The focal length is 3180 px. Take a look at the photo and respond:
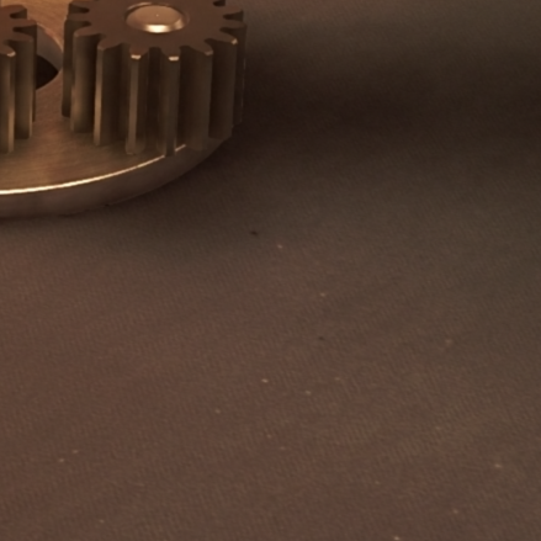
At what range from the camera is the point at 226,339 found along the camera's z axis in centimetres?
67.9

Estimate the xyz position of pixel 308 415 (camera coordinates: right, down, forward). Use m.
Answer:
(0.008, 0.030, 0.655)

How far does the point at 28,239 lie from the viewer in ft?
2.330

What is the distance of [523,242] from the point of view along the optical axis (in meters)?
0.723

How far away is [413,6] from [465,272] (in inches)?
5.35

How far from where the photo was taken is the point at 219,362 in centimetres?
67.0

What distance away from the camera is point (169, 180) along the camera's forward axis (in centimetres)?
73.6

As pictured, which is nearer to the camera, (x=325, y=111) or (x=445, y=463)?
(x=445, y=463)

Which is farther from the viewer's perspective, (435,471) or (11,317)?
(11,317)

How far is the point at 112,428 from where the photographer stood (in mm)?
647

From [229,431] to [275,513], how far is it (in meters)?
0.030

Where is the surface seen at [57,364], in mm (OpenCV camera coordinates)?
(-45, 20, 666)

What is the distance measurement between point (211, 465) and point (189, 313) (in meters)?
0.058

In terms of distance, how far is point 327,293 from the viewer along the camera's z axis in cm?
69.8

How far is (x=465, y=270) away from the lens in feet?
2.329

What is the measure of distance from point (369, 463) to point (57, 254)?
102 millimetres

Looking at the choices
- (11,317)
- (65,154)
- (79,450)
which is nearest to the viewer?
(79,450)
